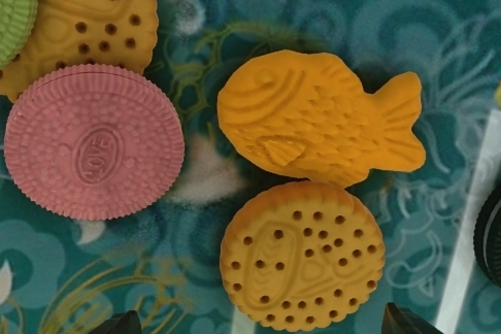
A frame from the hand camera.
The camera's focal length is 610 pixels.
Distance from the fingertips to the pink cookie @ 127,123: 0.054 m.
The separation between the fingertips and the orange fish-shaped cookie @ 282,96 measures 0.054 m.
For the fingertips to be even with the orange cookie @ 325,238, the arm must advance 0.031 m.
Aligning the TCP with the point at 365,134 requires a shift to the right.
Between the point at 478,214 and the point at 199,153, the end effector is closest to the point at 199,153.
